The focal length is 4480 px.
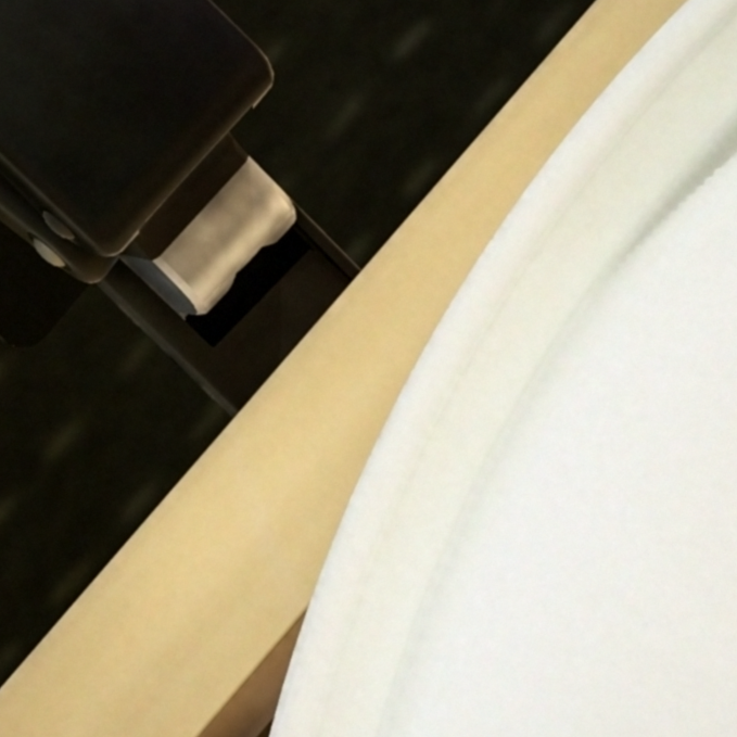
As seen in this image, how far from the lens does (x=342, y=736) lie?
1.172ft

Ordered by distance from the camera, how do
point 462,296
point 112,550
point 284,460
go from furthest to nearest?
1. point 112,550
2. point 284,460
3. point 462,296

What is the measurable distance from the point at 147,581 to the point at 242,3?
2.345 ft

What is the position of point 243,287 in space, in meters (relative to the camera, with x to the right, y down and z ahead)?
(-0.014, -0.009, 0.506)

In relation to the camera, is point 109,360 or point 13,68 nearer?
point 13,68

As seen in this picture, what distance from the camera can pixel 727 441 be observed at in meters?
0.369

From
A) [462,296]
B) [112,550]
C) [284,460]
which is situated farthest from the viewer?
[112,550]

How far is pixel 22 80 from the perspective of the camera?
0.459m

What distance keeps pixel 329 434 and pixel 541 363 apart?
0.074m

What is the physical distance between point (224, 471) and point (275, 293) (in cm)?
6.4

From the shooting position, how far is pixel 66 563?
1.111 metres

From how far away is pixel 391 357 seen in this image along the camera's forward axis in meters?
0.443

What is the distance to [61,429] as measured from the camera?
1119mm

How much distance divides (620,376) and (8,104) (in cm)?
10.9

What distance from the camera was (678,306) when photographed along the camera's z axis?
0.372 m

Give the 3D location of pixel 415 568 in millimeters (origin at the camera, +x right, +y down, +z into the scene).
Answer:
(4, 16, 363)

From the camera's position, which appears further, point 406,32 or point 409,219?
point 406,32

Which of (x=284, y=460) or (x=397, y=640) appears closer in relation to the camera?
(x=397, y=640)

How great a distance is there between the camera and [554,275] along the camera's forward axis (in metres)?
0.365

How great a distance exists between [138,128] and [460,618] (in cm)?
11.1

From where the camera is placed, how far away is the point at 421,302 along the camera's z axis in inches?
17.50

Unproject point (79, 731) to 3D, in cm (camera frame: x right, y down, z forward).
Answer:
(-2.8, 3.5, 43.6)
